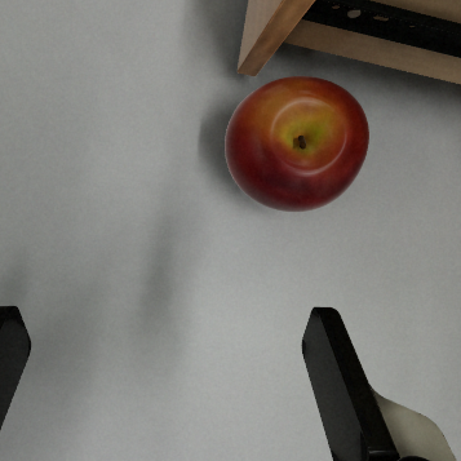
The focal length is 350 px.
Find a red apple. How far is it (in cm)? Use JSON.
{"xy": [273, 159], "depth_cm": 18.2}
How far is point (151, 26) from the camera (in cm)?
25.3
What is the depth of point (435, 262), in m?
0.262
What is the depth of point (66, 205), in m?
0.235
